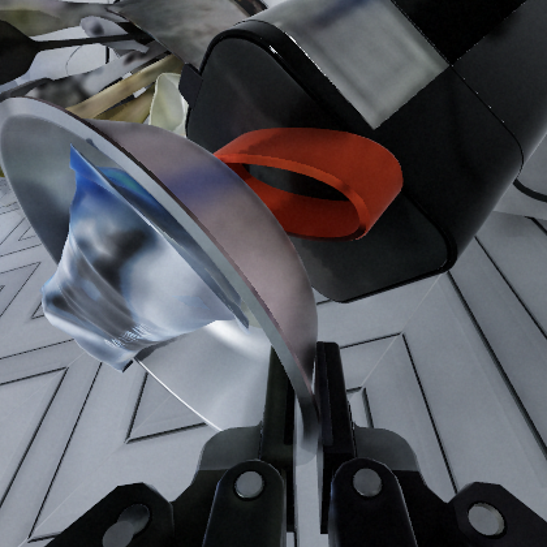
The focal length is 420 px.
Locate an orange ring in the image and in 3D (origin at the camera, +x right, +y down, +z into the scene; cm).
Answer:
(336, 158), at (2.6, -4.8, 16.5)

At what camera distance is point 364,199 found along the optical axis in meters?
0.157

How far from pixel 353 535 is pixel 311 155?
0.433 feet

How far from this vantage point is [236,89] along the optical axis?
0.659ft

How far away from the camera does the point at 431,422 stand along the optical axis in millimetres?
315

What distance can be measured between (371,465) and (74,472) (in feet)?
1.267

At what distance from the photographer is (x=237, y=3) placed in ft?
1.483

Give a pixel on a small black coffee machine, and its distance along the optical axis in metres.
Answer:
(513, 43), 0.232 metres

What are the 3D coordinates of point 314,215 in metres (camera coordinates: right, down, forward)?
(0.021, -0.031, 0.206)

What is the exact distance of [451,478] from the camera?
28.6 centimetres

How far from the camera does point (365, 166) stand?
0.533 feet

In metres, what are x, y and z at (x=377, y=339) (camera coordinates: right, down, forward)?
(0.093, 0.054, 0.382)

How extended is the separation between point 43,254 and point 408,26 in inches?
28.32

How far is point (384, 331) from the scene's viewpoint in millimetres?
386

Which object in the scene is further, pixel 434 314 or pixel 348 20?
pixel 434 314

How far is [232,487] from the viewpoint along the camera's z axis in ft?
0.258

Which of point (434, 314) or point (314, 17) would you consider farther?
point (434, 314)

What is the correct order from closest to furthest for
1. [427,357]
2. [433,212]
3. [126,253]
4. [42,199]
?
[126,253] < [42,199] < [433,212] < [427,357]

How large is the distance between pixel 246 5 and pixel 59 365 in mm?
463
